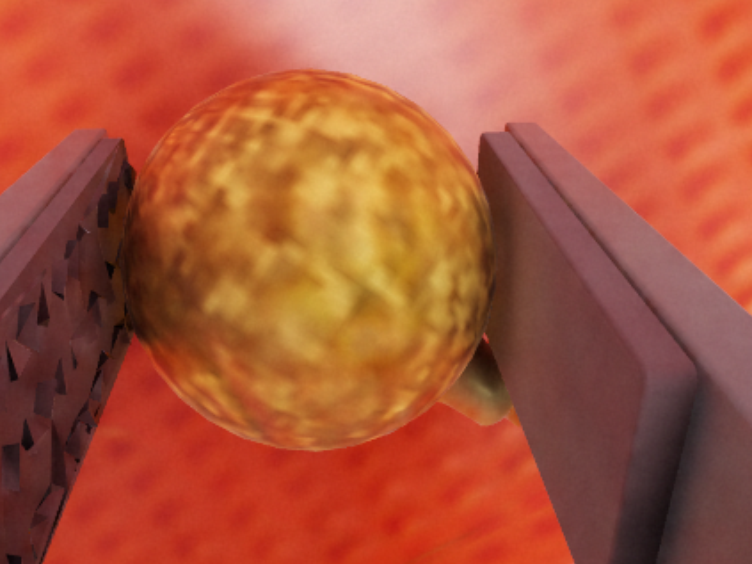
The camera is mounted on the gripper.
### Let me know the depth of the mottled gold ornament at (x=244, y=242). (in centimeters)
7.0 cm

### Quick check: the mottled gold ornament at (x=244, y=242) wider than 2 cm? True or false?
True

